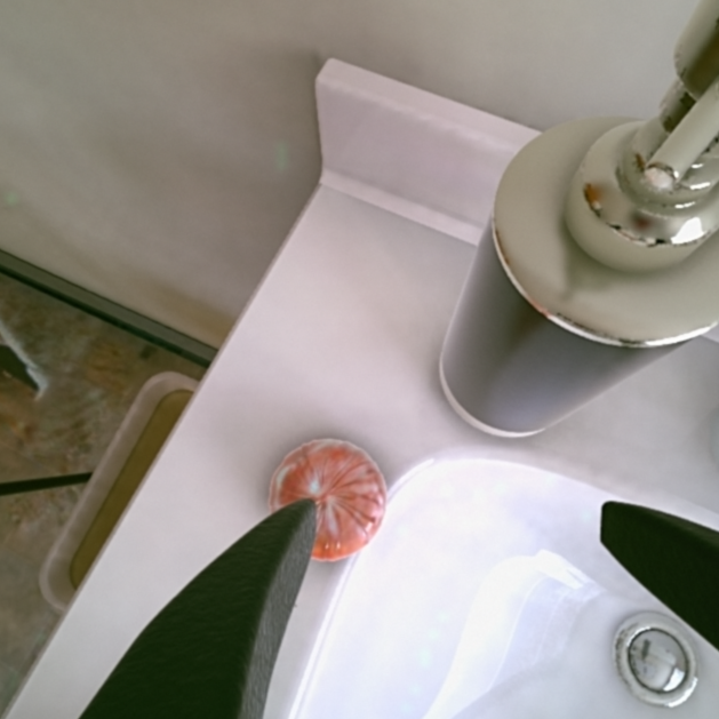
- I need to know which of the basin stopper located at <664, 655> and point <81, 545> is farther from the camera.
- Point <81, 545>.
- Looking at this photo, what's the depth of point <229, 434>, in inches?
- 10.1 in.
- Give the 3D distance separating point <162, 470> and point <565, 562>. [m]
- 0.255 m.
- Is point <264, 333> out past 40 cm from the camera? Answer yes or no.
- No.
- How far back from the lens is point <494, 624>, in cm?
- 32.6 cm.
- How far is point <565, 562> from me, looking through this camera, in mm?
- 346 mm.
